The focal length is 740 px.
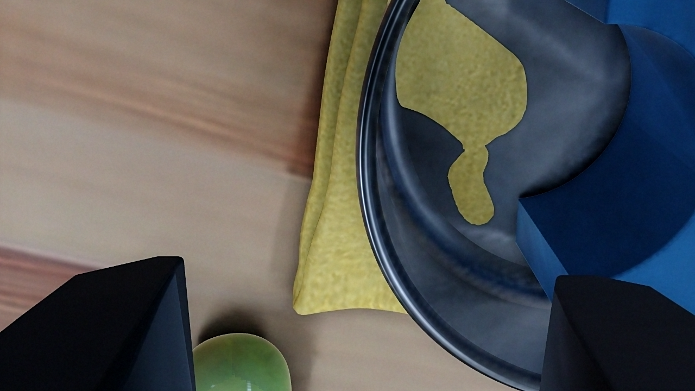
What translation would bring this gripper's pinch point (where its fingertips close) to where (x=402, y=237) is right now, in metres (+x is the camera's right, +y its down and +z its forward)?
(0.008, -0.009, 0.036)

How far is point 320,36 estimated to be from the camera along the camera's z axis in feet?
0.43

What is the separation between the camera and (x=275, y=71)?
0.440ft

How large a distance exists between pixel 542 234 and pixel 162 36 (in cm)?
7.5

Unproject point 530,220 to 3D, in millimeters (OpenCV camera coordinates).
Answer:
(33, 5, 133)

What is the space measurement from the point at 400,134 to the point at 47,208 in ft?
0.23

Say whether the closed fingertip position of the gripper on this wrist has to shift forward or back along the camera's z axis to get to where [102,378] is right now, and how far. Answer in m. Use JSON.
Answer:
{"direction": "back", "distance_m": 0.030}

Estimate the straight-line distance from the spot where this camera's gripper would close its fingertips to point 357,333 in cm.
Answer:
7.1

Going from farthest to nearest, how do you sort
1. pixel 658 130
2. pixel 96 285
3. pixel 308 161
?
pixel 308 161
pixel 658 130
pixel 96 285

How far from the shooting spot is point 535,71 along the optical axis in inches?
5.10

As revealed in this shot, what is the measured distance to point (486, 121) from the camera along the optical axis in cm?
13.3

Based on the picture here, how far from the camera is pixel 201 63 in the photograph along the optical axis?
13.2cm

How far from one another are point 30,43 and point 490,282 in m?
0.10

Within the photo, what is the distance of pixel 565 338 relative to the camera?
7.6 cm

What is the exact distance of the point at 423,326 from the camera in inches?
4.61

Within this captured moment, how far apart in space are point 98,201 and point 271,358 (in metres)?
0.05

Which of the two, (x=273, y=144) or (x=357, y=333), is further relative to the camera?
(x=357, y=333)

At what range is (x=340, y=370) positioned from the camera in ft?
0.54

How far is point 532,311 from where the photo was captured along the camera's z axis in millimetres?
145

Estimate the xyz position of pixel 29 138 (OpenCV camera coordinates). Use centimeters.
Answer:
(-5.8, -1.1, 13.5)

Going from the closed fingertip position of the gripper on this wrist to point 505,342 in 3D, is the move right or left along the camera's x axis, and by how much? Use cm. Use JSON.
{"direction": "right", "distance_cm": 2.6}

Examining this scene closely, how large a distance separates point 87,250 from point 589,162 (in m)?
0.10

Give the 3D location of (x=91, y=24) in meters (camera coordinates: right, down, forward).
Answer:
(-0.044, -0.030, 0.128)

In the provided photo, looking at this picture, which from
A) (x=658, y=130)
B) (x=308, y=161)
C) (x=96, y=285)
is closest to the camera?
(x=96, y=285)

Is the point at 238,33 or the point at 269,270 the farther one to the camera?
the point at 269,270

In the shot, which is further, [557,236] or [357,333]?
[357,333]

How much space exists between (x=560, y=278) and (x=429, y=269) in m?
0.05
